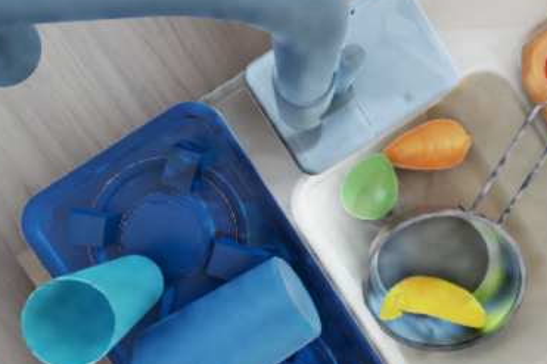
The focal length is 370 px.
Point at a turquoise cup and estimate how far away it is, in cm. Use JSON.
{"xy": [105, 313], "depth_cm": 16.4}
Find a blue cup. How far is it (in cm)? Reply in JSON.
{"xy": [221, 323], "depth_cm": 14.6}
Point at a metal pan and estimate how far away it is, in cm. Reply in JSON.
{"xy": [471, 240], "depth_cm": 24.8}
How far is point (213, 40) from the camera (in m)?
0.303
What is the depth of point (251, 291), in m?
0.149
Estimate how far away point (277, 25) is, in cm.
6.7
